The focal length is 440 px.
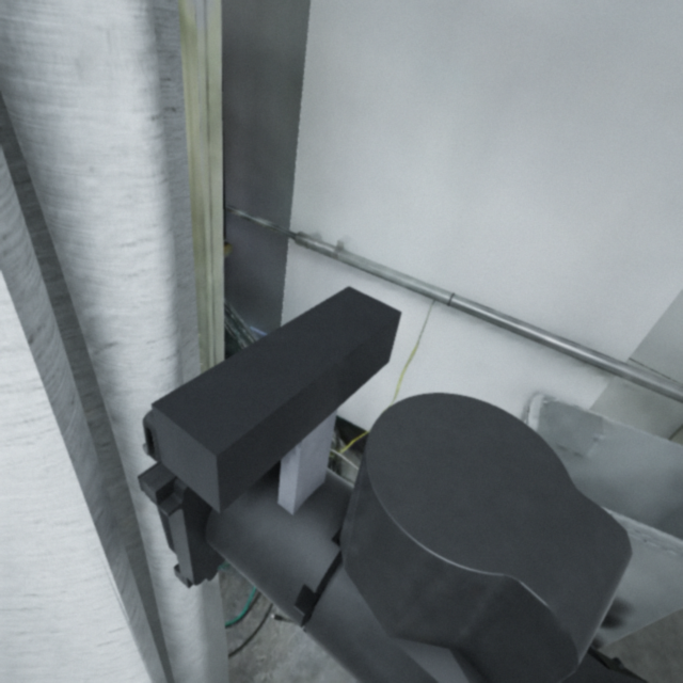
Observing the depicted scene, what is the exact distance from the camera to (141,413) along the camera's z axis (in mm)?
212

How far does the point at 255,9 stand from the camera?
1.15 meters

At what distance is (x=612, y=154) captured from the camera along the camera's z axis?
94.6 cm

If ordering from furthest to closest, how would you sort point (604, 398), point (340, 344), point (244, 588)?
point (604, 398)
point (244, 588)
point (340, 344)

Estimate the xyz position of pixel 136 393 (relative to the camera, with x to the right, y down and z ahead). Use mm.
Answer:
(-95, 24, 203)

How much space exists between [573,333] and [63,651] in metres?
1.23

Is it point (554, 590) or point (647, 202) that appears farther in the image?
point (647, 202)

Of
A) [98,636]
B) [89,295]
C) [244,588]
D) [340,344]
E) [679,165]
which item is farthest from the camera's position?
[244,588]

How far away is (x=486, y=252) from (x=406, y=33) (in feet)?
1.82

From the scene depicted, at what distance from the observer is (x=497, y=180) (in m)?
1.08

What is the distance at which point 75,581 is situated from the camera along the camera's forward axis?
0.701ft

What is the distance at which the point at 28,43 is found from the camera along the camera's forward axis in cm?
11.8

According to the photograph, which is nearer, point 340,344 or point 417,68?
point 340,344

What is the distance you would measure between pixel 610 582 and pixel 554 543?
15mm

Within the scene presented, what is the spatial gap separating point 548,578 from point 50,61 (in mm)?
182

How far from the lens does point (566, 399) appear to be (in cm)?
129.3

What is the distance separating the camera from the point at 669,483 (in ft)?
4.16

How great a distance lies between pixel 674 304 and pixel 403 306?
0.81 meters

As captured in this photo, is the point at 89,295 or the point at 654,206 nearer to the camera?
the point at 89,295

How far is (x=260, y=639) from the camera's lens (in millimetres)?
1306

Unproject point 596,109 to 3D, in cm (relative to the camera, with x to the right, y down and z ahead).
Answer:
(53.2, -48.5, 92.0)

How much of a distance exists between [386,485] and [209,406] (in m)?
0.05

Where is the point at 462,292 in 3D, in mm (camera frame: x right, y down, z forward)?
(352, -141, 1278)
